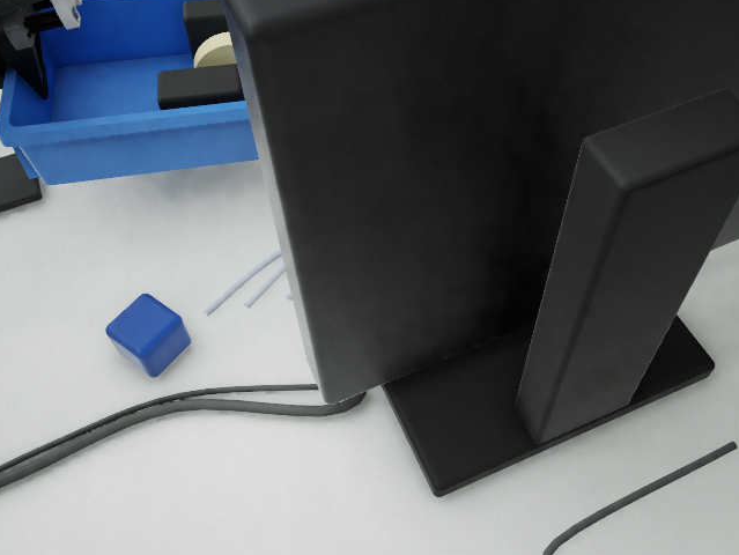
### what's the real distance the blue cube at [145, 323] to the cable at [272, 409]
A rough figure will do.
0.12 metres.

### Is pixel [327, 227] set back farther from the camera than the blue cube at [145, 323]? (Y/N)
N.

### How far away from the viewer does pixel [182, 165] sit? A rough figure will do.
0.65 metres.

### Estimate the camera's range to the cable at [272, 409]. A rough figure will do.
0.58 metres.

